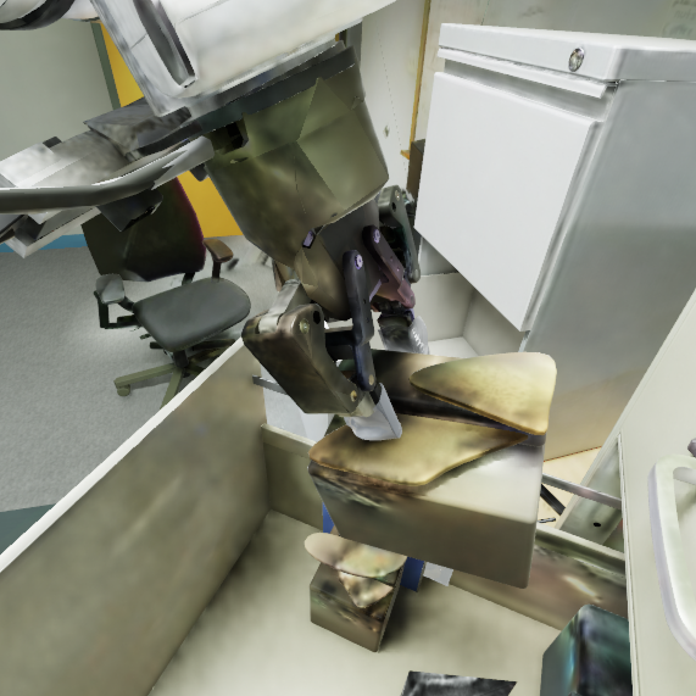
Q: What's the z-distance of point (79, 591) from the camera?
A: It's roughly 32.3 cm from the lens.
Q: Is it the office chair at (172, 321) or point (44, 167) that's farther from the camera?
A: The office chair at (172, 321).
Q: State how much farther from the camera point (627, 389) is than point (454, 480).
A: Point (627, 389) is 57.6 cm farther back.
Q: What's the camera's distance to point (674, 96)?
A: Approximately 47.9 cm.
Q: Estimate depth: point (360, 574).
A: It's about 43.3 cm away.
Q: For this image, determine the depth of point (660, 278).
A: The depth is 65.0 cm.
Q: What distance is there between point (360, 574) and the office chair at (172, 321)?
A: My estimate is 178.4 cm.
